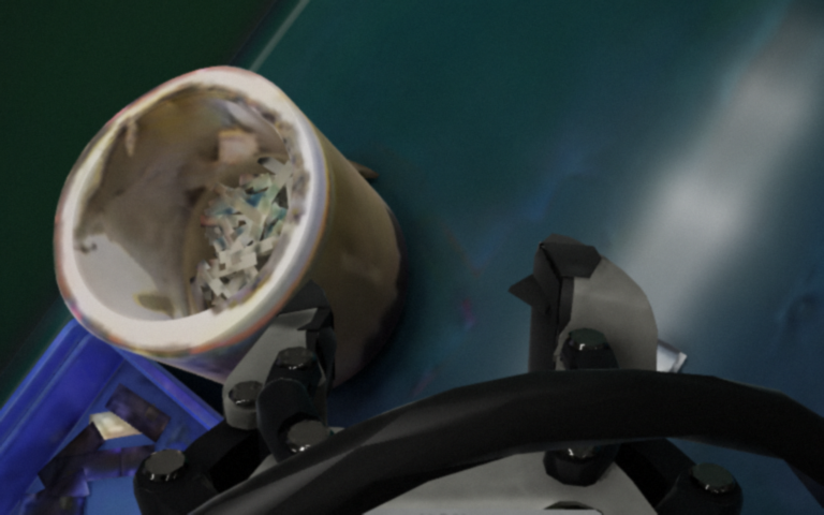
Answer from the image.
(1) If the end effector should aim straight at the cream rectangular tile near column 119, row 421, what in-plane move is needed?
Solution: Left 13.2cm and down 11.5cm
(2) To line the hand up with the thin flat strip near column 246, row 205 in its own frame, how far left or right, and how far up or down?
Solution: Left 7.3cm and down 2.4cm
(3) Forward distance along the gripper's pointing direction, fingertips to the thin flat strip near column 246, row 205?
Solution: About 13.8cm
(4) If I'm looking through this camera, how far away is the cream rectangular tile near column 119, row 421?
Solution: About 37.6cm
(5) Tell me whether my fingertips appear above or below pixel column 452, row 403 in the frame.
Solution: Above
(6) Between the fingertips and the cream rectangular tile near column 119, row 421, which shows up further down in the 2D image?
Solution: The cream rectangular tile near column 119, row 421
